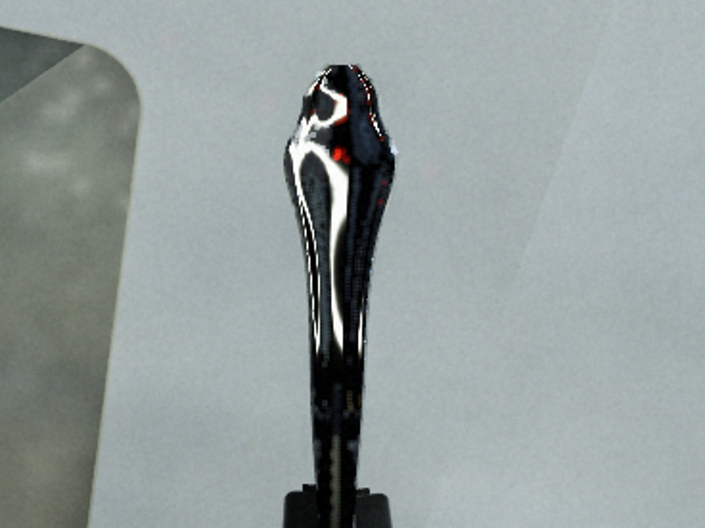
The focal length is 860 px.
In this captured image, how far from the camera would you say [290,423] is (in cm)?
29.9

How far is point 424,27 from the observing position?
235 millimetres

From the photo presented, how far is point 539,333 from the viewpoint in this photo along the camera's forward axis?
284mm

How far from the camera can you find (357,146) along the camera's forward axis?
5.30 inches

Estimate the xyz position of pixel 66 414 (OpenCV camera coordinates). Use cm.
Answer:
(-16.7, 8.7, 49.9)

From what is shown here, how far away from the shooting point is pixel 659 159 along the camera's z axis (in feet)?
0.84

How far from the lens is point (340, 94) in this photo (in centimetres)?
13.1

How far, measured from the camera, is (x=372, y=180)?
0.451 feet

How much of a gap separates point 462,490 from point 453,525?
0.055 ft

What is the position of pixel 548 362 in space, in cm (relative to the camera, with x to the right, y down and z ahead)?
(6.5, 3.2, 29.0)

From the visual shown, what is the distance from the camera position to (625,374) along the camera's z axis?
11.54 inches

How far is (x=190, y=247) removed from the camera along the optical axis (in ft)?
0.87

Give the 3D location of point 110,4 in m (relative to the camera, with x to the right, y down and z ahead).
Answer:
(-0.066, -0.071, 0.229)
